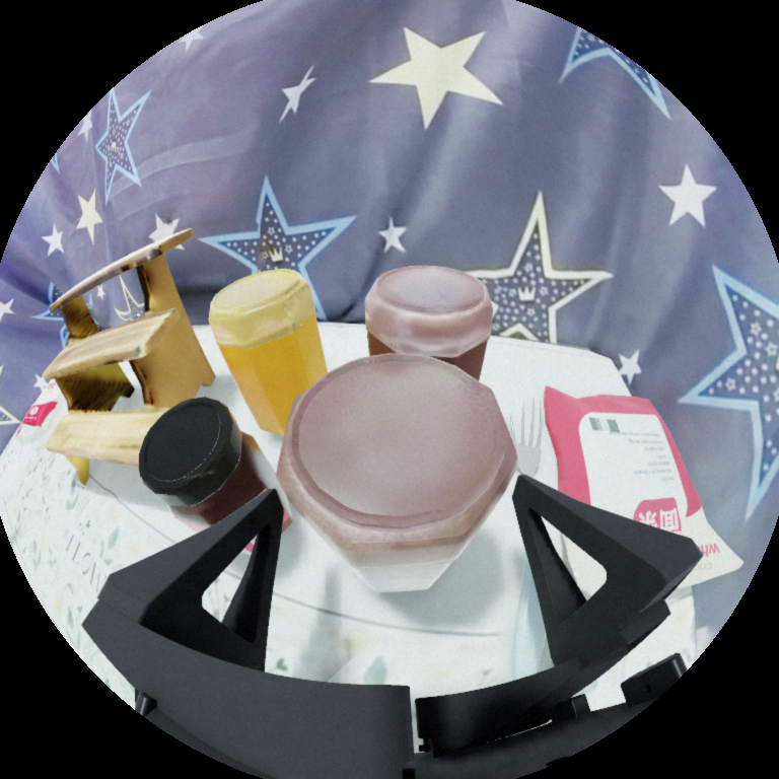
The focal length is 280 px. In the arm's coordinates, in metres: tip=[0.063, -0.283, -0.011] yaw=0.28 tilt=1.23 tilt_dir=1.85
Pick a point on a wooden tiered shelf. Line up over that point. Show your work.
Wooden tiered shelf: pixel (165, 379)
Spot straight below the gripper: (399, 540)
Gap right in the picture ≈ -0.183 m
Gap up in the picture ≈ 0.096 m
Picture right, in the arm's axes = (cos(yaw), sin(yaw)) = (cos(0.28), sin(0.28)) = (0.961, 0.276)
Picture up, in the arm's axes = (-sin(yaw), cos(yaw)) = (-0.276, 0.961)
Move = gap right × picture right + gap up × picture up = -0.183 × (0.961, 0.276) + 0.096 × (-0.276, 0.961) = (-0.202, 0.042) m
Target = tip + move = (0.063, -0.283) + (-0.202, 0.042) = (-0.139, -0.241) m
Length of the move = √((-0.202)² + 0.042²) = 0.206 m
Already lined up (within 0.02 m)? 0.206 ≥ 0.02, so no
